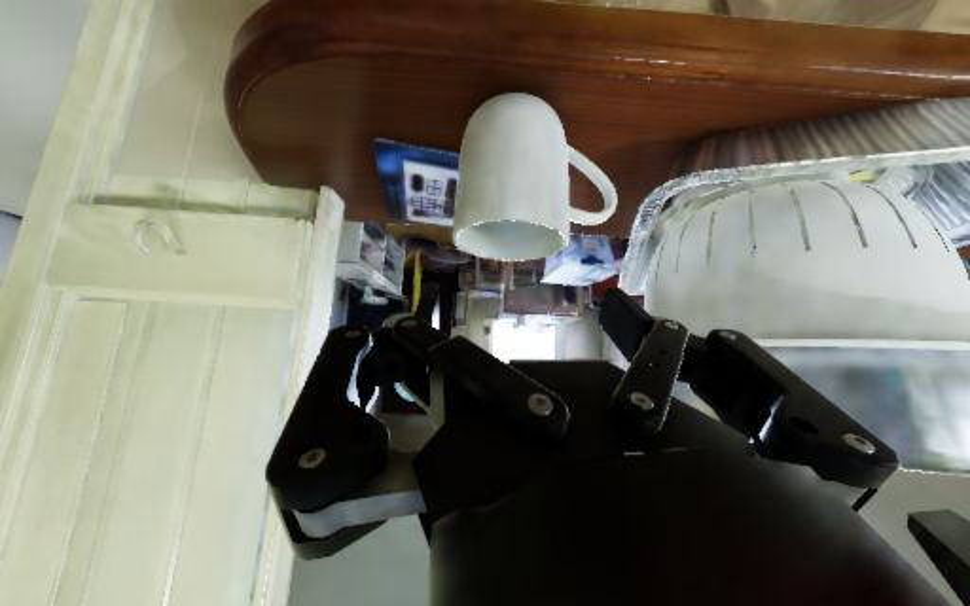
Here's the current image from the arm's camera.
The depth of the white mug is 0.189 metres.
The axial distance from the jaws to the spot at (652, 52) is 0.078 metres.
Aligning the TCP with the spot at (686, 317) requires a shift to the right.
The Euclidean distance from the gripper fingertips to the spot at (578, 112) is 0.154 metres.
Moving straight along its axis, the tool tip reaches the level of the spot at (686, 317) after 0.064 metres.
You point straight at the spot at (652, 52) after moving 0.090 metres to the right and 0.121 metres up.
